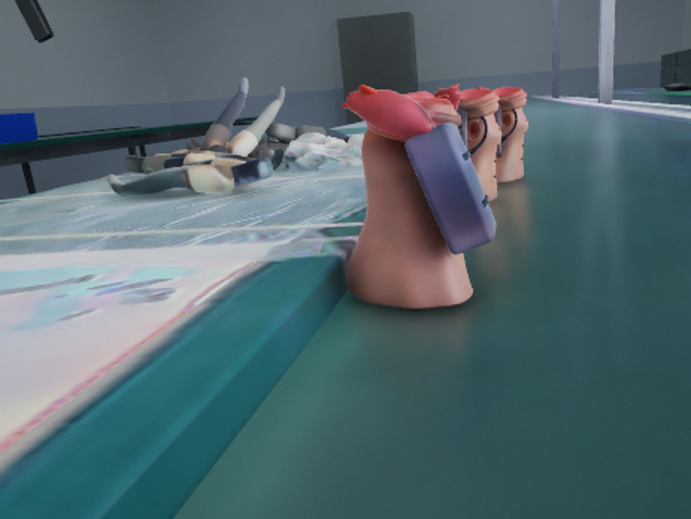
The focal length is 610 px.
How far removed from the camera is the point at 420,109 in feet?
0.68

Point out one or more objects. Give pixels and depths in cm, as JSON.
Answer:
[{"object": "crumpled white rag", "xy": [300, 151], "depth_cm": 61.3}]

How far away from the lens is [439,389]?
0.534ft

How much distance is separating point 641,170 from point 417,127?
1.304 feet

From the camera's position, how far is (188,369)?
0.16 m

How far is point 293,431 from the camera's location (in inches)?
5.92

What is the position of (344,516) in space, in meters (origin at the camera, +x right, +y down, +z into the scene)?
(0.000, 0.050, 0.116)

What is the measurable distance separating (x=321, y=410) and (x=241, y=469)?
0.095 ft

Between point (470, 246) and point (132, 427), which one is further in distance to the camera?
point (470, 246)

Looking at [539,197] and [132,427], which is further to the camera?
[539,197]

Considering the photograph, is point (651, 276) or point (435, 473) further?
point (651, 276)

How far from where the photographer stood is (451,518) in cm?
11.2

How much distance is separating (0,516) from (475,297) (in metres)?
0.17

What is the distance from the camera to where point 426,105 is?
0.22 m

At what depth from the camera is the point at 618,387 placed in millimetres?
153

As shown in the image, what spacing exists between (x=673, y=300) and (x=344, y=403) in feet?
0.42

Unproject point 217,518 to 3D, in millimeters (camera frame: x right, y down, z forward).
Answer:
(-25, 51, 121)

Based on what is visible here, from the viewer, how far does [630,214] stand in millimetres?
355
